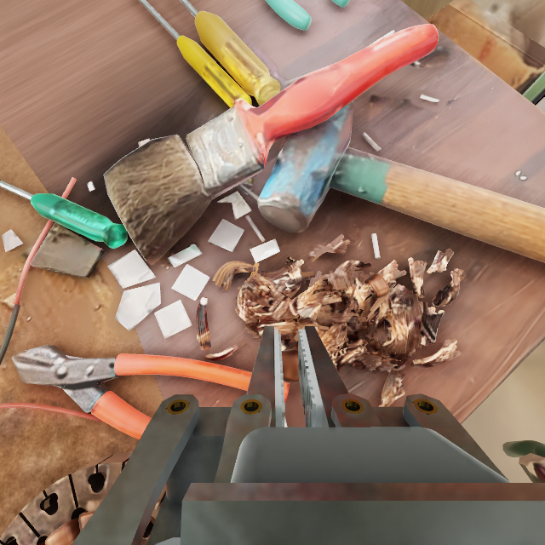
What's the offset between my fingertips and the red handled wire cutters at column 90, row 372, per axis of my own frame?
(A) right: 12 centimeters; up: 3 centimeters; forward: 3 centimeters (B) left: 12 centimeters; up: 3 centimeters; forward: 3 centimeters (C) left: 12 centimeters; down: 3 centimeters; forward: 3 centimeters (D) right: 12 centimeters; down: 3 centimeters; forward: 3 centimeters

C

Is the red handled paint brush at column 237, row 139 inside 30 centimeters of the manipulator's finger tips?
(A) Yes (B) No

A

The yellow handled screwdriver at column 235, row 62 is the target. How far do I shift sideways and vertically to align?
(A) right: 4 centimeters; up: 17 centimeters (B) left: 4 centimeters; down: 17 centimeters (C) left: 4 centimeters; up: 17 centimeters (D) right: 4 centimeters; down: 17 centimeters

C

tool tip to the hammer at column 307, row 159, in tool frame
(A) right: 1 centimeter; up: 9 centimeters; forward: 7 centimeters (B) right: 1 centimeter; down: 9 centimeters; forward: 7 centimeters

A

